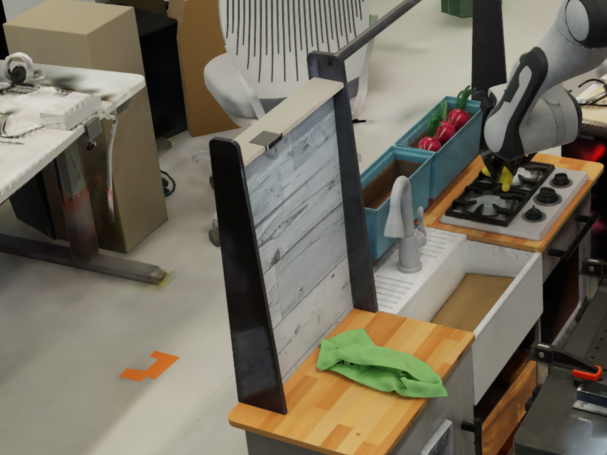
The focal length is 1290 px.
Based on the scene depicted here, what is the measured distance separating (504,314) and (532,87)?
46.6cm

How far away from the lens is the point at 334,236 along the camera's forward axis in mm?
2323

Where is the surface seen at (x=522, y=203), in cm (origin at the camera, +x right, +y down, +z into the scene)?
(45.7, -5.0, 268.5)

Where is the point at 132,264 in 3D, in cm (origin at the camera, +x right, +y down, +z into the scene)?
(-49.8, 10.7, 373.2)

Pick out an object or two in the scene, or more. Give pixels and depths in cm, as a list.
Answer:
- toy radish [434,126]: 270.2 cm
- grey tap [399,193]: 238.8 cm
- green cloth [360,350]: 223.6 cm

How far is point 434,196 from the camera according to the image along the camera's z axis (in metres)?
2.689

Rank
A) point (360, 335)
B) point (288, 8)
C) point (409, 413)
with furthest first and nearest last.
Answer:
1. point (288, 8)
2. point (360, 335)
3. point (409, 413)

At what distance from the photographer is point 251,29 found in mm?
3485

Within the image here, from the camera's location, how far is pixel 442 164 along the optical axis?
2.674m

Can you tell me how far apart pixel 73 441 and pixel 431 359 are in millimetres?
1164

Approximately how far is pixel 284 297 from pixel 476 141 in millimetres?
808

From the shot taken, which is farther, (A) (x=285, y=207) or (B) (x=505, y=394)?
(B) (x=505, y=394)

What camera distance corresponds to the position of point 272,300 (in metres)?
2.168

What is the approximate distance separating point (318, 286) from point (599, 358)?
1.872ft

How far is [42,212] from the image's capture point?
3.937 meters

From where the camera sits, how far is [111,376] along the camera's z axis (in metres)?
3.309

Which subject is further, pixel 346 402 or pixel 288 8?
pixel 288 8

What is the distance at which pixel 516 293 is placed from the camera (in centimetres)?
248.6
